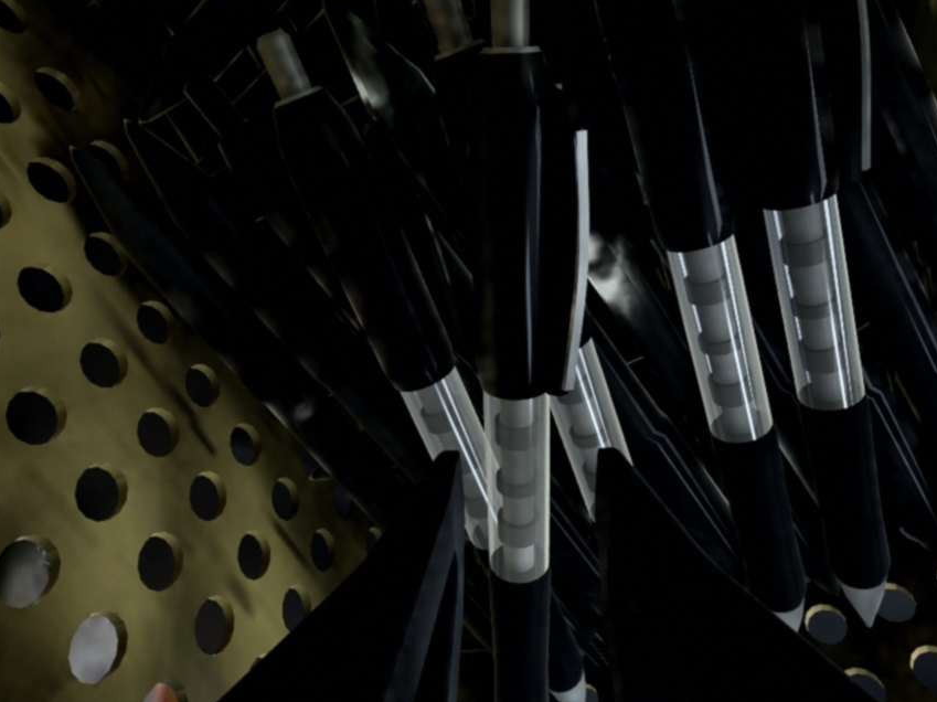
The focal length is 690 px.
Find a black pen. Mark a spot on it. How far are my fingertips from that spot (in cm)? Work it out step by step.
Where the fingertips would meet: at (529, 478), depth ≈ 11.1 cm
Black pen: at (506, 142), depth ≈ 8.6 cm
Forward = object depth - fingertip depth = 8.6 - 11.1 = -2.5 cm
Right of the fingertips ≈ -0.4 cm
Down from the fingertips ≈ -4.7 cm
Total distance = sqrt(forward^2 + right^2 + down^2) = sqrt((-2.5)^2 + (-0.4)^2 + (-4.7)^2) = 5.3 cm
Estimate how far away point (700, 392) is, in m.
0.123
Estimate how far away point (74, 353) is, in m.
0.109
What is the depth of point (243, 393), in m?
0.143
